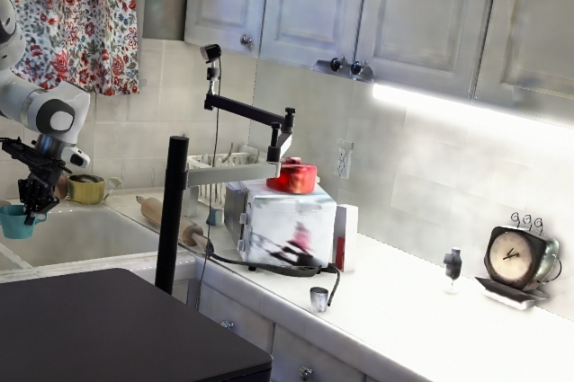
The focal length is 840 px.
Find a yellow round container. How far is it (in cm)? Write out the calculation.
Position in the image: (94, 187)
Endpoints: (68, 187), (112, 191)
Span in the image = √((112 - 68)² + (191 - 187)²) = 44 px
Real span ≈ 12.9 cm
Distance from the camera = focal length × real span / span in the image = 840 × 12.9 / 44 = 246.3 cm
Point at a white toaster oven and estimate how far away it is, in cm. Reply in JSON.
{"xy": [274, 242], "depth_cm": 209.8}
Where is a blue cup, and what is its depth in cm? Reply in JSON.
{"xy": [13, 220], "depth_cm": 203.8}
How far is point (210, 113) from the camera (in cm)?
281.5
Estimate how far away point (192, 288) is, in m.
2.192
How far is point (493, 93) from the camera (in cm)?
180.9
